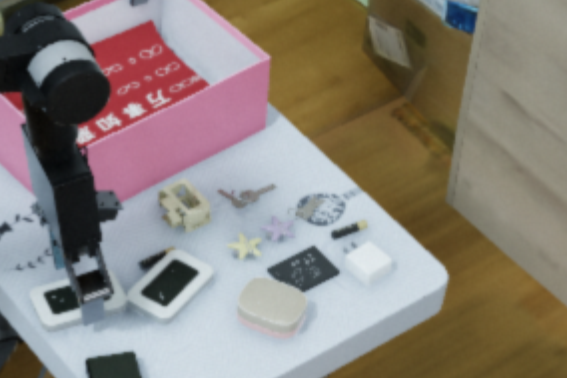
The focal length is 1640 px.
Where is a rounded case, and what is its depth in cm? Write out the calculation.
Location: (272, 307)
Opposite edges: (237, 296), (305, 318)
Apparent size = sqrt((305 - 237)^2 + (318 - 296)^2) = 71 px
Actual size ≈ 7.5 cm
Depth = focal length * actual size / apparent size = 1640 * 7.5 / 71 = 173.2 cm
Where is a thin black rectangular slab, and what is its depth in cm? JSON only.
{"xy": [316, 265], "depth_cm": 179.4}
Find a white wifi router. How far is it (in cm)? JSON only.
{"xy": [170, 301], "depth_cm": 172.1}
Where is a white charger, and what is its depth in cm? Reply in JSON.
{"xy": [362, 263], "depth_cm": 178.3}
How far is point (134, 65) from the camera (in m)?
1.955
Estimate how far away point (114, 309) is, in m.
1.708
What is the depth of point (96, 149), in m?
1.742
